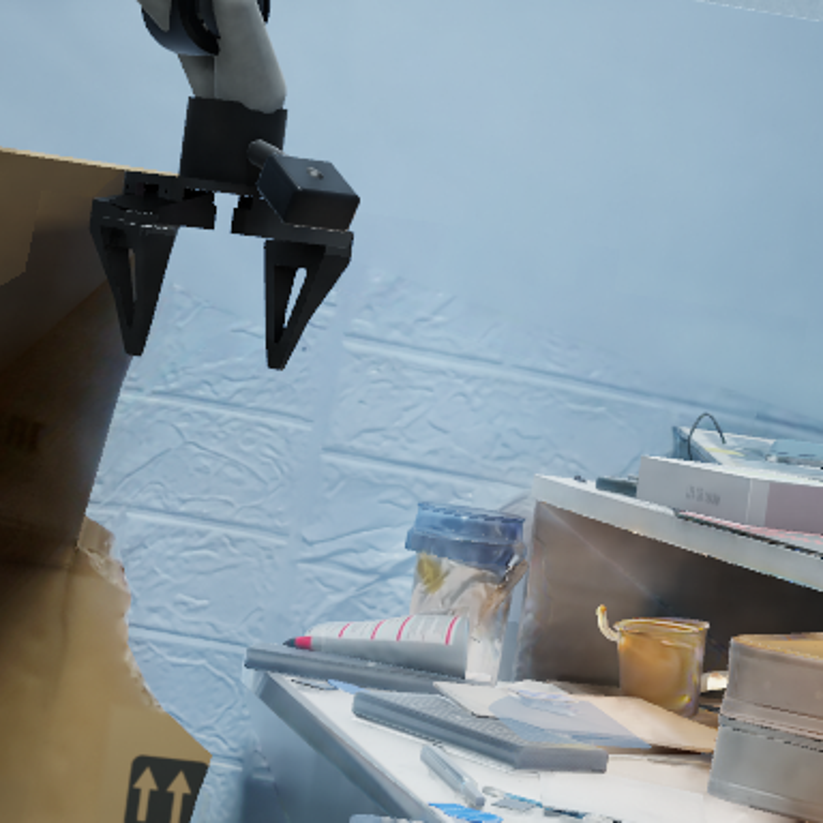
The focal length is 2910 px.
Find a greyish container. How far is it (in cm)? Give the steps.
Location: (796, 764)
Edge pixels: (759, 810), (780, 730)
Span in the image = √((780 - 759)² + (810 - 730)²) = 83 px
Real span ≈ 4.4 cm
Depth = focal length × real span / span in the image = 2910 × 4.4 / 83 = 154.3 cm
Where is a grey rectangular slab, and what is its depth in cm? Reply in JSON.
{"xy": [459, 729], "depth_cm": 161.3}
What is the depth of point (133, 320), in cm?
160.6
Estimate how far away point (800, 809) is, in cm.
153.7
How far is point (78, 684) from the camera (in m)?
1.88
